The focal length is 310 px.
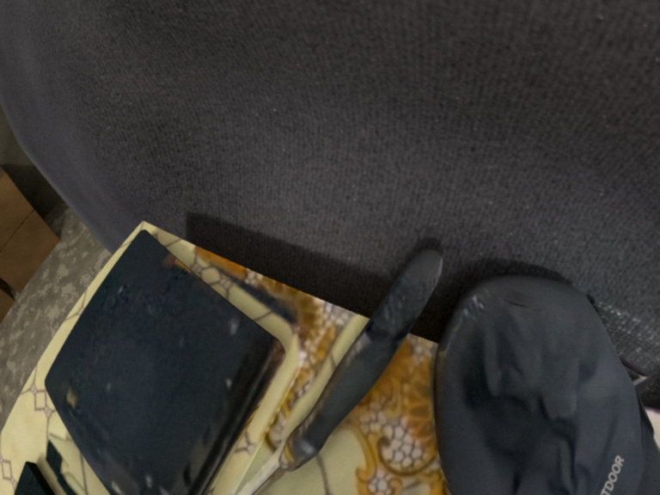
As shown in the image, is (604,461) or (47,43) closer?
(604,461)

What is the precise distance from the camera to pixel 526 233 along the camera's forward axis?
0.879 feet

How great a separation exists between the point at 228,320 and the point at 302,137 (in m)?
0.204

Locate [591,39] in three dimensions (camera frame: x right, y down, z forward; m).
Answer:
(0.143, -0.113, 0.101)

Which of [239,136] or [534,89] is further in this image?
[239,136]

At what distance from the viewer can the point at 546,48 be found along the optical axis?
0.414 feet

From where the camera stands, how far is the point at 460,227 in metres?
0.299

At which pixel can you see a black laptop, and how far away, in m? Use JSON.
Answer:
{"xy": [155, 409], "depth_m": 0.186}

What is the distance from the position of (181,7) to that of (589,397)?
446mm

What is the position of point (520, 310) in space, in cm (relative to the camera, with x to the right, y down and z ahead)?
(14.5, 4.8, 20.5)

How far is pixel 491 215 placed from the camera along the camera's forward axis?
27.8 centimetres

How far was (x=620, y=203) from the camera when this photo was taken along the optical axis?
188 millimetres

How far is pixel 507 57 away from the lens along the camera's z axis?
15.0cm

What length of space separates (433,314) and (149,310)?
0.302 m

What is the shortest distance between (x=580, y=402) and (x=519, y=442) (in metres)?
0.061

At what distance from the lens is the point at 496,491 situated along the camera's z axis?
0.439 feet

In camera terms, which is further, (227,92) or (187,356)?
(227,92)

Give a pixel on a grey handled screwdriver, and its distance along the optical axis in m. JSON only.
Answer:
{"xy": [421, 281], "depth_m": 0.233}

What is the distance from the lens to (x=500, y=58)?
0.504 ft
